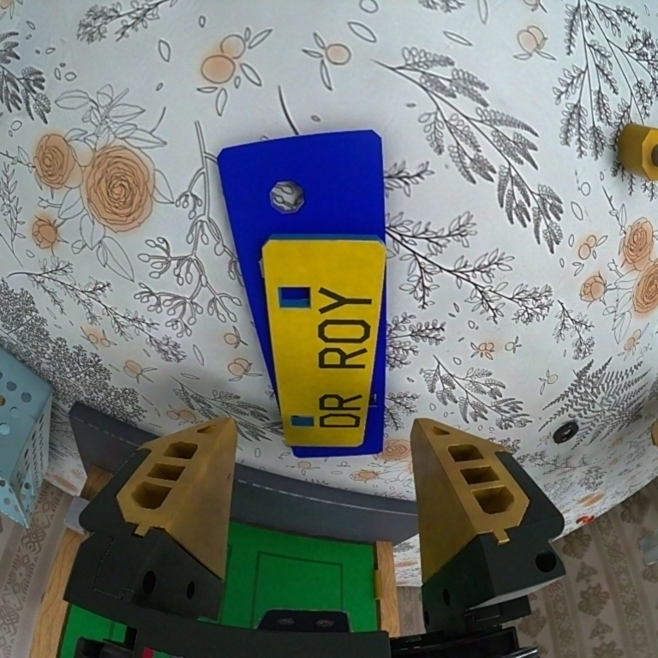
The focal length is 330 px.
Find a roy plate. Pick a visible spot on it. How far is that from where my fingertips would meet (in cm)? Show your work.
Where the fingertips would meet: at (322, 427), depth ~ 12.5 cm
Roy plate: at (341, 312), depth ~ 13.3 cm
Ahead = object depth - fingertip depth = 13.3 - 12.5 = 0.8 cm
Right of the fingertips ~ 0.8 cm
Down from the fingertips ~ -4.4 cm
Distance = sqrt(ahead**2 + right**2 + down**2) = sqrt(0.8**2 + 0.8**2 + (-4.4)**2) = 4.5 cm
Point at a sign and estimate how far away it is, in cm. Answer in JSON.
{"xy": [341, 175], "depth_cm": 10.8}
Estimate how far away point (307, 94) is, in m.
0.097
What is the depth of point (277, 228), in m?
0.120
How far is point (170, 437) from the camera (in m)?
0.102
